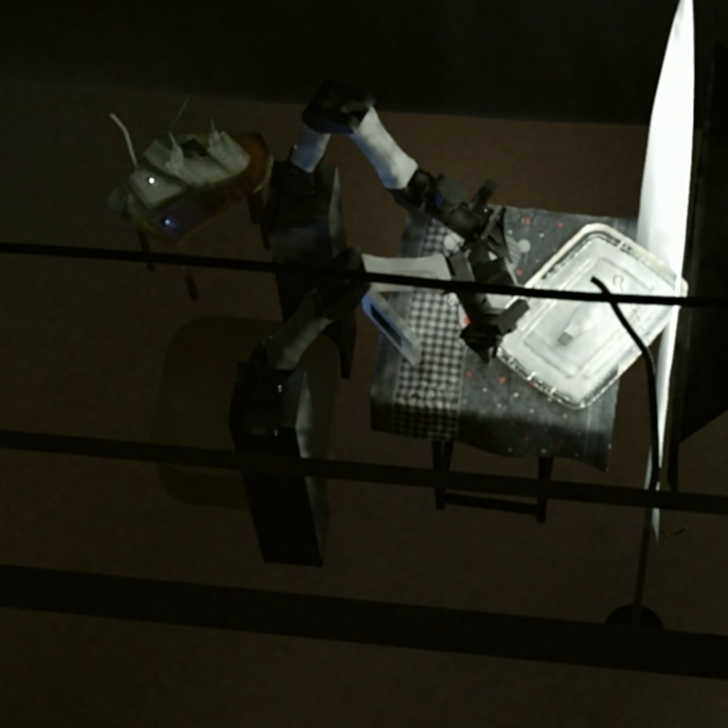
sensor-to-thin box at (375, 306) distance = 14 feet
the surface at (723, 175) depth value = 14 feet
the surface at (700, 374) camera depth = 14 feet
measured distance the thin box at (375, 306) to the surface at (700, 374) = 2 feet
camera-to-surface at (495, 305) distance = 15 feet
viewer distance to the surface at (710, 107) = 13 feet
